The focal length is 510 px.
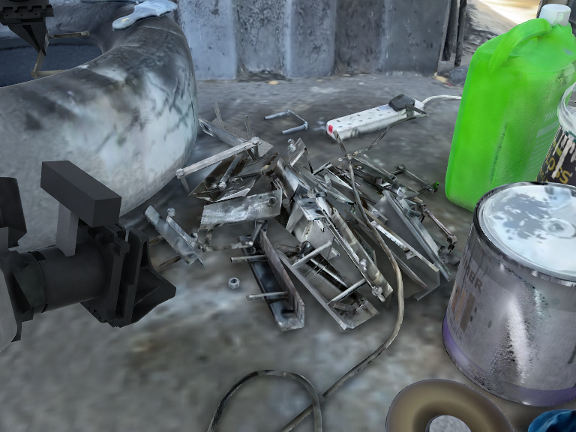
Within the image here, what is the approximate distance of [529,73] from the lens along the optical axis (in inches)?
26.15

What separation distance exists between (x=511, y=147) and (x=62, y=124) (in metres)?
0.610

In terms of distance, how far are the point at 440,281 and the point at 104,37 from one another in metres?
0.738

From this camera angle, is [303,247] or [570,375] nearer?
[570,375]

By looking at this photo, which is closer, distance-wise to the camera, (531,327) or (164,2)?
(531,327)

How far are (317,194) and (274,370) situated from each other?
10.88 inches

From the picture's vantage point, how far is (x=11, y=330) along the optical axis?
1.091 ft

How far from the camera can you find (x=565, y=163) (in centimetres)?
65.6

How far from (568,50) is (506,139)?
156mm

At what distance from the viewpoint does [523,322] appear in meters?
0.486

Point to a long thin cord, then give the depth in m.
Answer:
[214, 421], 0.525 m

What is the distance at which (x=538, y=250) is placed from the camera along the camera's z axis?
1.586ft

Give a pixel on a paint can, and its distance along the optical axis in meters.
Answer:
(496, 337), 0.515 meters

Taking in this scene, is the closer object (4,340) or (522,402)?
(4,340)

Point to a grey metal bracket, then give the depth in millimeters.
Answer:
(223, 135), 999 millimeters

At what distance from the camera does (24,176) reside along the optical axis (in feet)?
2.128

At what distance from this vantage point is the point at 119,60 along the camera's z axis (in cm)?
74.1

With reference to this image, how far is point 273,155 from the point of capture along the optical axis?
0.847m

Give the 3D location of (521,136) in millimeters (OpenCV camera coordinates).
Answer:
(328, -111, 719)

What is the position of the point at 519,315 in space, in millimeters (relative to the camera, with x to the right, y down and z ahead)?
(219, 94, 485)
